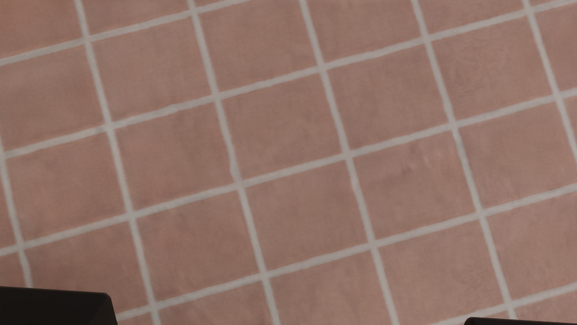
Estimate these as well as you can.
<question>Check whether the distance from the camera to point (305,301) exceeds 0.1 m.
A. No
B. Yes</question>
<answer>B</answer>
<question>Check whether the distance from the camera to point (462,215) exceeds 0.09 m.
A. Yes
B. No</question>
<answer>A</answer>
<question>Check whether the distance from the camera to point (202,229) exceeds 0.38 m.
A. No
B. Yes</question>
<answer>A</answer>
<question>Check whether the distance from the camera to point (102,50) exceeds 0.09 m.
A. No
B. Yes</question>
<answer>B</answer>
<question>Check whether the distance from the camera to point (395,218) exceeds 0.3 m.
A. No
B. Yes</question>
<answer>A</answer>
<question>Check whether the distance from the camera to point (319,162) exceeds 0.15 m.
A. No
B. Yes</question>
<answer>B</answer>
